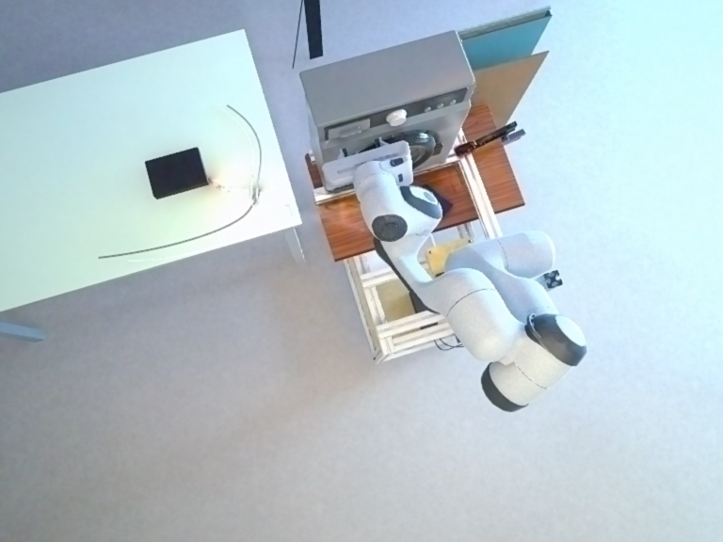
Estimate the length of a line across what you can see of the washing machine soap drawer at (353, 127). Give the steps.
Actual size ≈ 10.1 cm
Edges: (328, 135), (369, 123)
Apparent size = √((369 - 328)² + (135 - 123)²) = 43 px
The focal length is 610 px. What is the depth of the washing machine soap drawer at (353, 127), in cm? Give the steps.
Depth = focal length · actual size / apparent size = 610 · 10.1 / 43 = 143.3 cm
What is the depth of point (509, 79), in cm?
188.6
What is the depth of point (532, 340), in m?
1.073
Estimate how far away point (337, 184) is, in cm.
133.0
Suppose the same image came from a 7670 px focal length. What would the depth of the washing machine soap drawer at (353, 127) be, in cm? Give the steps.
Depth = focal length · actual size / apparent size = 7670 · 10.1 / 43 = 1801.6 cm
